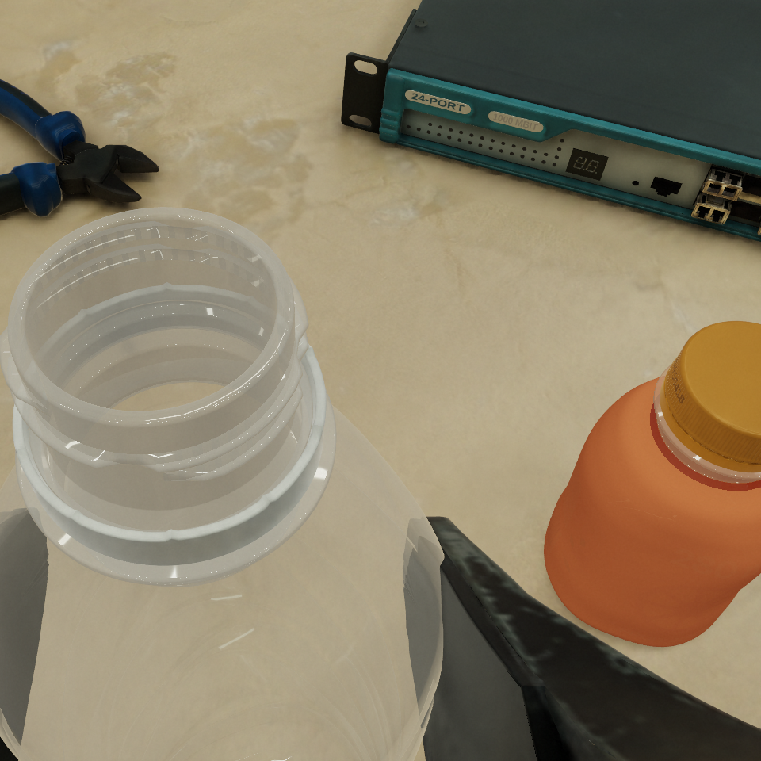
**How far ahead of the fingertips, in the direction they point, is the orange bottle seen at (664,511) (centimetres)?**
Around 7.6 centimetres forward.

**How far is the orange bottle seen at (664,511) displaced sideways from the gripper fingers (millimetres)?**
Something like 120 millimetres to the right.

